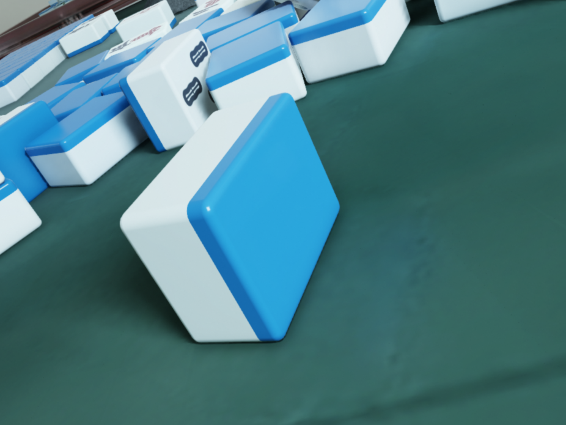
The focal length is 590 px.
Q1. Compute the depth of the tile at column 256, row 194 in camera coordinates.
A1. Approx. 11.3cm

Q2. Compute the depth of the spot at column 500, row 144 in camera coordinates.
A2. Approx. 14.2cm

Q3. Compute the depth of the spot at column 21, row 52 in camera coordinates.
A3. Approx. 72.0cm

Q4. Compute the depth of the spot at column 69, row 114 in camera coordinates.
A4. Approx. 27.0cm

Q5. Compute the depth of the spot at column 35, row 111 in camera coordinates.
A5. Approx. 26.2cm

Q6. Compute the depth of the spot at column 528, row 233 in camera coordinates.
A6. Approx. 11.3cm

